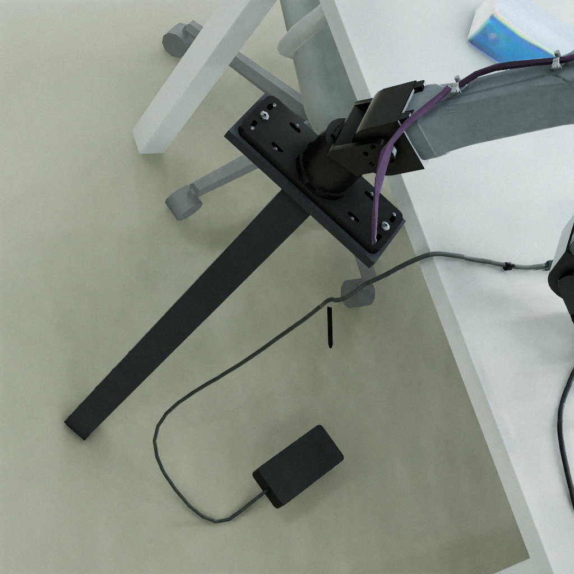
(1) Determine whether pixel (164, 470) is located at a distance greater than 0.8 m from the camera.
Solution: Yes
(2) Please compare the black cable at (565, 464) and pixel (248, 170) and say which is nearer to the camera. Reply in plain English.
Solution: I'd say the black cable at (565, 464).
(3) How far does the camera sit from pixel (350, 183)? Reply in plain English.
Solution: Somewhere near 1.28 m.
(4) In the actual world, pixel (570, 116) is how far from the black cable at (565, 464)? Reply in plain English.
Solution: About 0.39 m, straight-line.
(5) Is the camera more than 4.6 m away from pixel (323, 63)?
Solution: No
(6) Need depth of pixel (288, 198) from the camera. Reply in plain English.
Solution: 1.34 m from the camera.
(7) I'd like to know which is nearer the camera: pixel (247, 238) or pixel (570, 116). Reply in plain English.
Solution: Pixel (570, 116), by the look of it.
